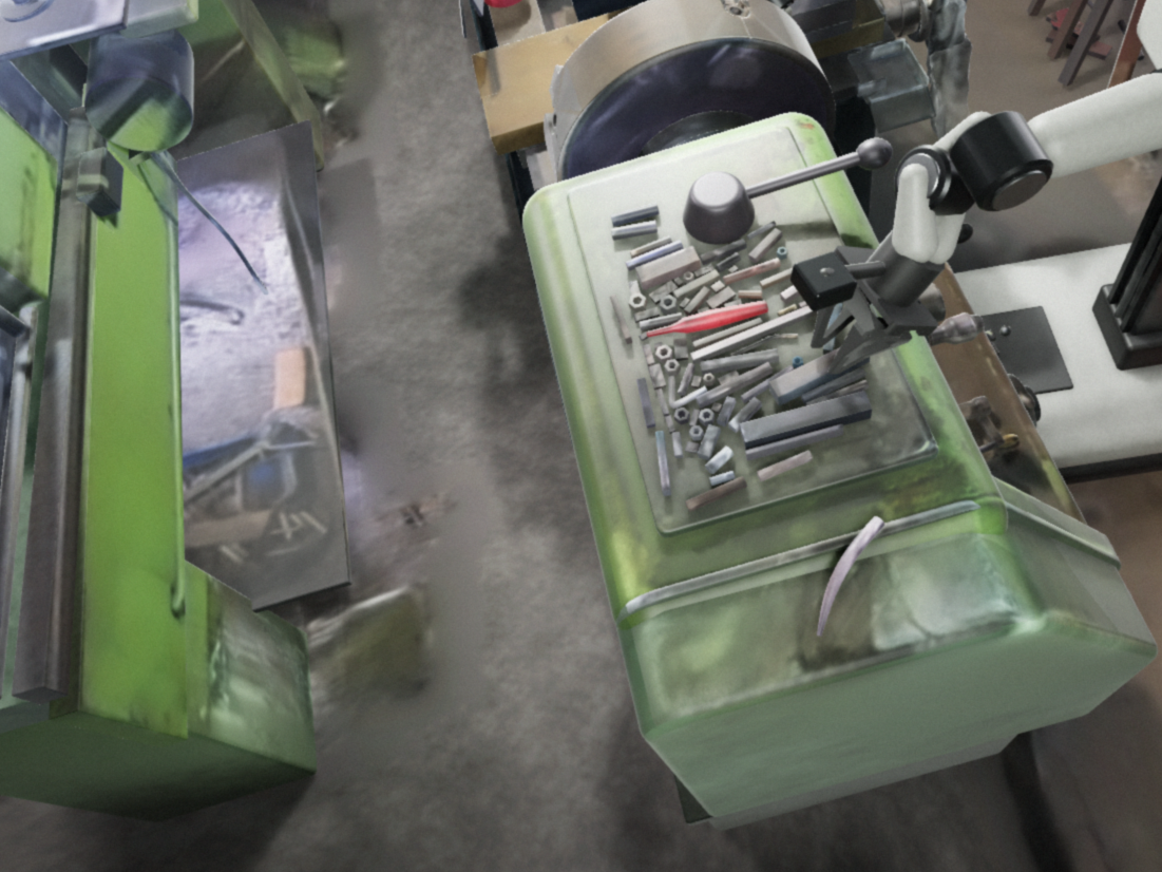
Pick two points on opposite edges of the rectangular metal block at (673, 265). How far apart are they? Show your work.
Physical size ≈ 6.8 cm
Opposite edges: (638, 279), (697, 256)
Size in pixels = √((697 − 638)² + (279 − 256)²) = 63 px
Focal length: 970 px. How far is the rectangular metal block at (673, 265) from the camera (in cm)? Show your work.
Distance = focal length × physical size / size in pixels = 970 × 6.8 / 63 = 104.7 cm
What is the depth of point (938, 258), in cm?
84.4
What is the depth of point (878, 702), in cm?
96.8
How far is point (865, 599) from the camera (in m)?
0.86
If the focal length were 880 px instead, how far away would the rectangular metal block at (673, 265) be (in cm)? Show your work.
Distance = focal length × physical size / size in pixels = 880 × 6.8 / 63 = 95.0 cm
